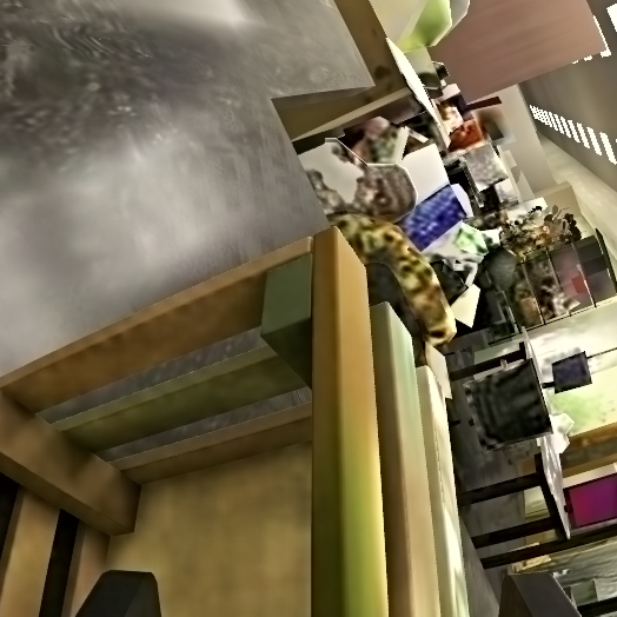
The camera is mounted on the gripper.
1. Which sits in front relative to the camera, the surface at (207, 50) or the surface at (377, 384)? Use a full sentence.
Weighing the surface at (207, 50) against the surface at (377, 384) for camera distance, the nearer is the surface at (377, 384).
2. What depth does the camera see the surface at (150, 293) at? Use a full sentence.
The distance between the lens and the surface at (150, 293) is 0.25 m.
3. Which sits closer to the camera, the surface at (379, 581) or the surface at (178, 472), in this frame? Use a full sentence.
Of the surface at (379, 581) and the surface at (178, 472), the shallower in depth is the surface at (379, 581).
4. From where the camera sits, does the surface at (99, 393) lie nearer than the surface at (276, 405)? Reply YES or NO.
YES
